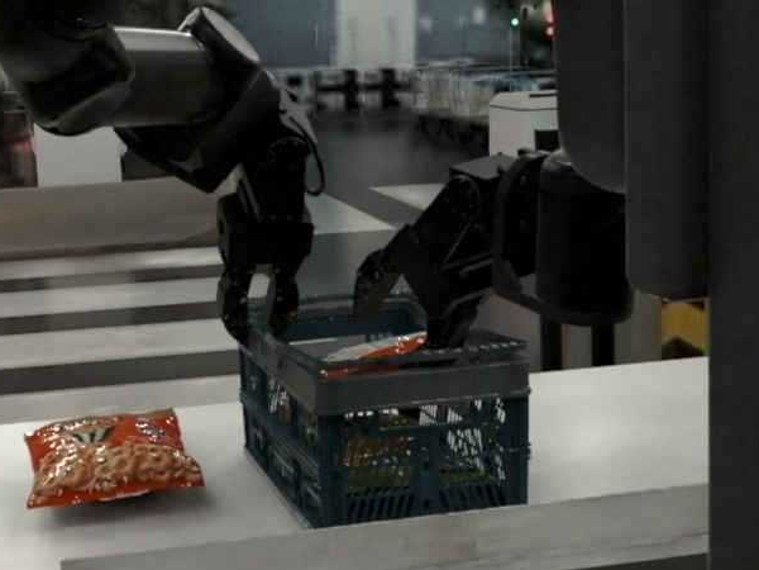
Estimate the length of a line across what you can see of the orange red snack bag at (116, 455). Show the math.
Physical span ~ 15.3 cm
Edge pixels: (31, 466), (184, 447)
Span in pixels = sqrt((184 - 31)**2 + (466 - 447)**2) = 154 px
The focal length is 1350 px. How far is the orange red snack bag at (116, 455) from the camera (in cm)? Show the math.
Distance from the camera = focal length * physical span / span in pixels = 1350 * 15.3 / 154 = 134.1 cm
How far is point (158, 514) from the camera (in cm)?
128.7
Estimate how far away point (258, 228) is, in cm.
123.0
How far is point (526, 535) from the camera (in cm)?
114.9
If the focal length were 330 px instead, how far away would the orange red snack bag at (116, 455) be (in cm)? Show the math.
Distance from the camera = focal length * physical span / span in pixels = 330 * 15.3 / 154 = 32.8 cm
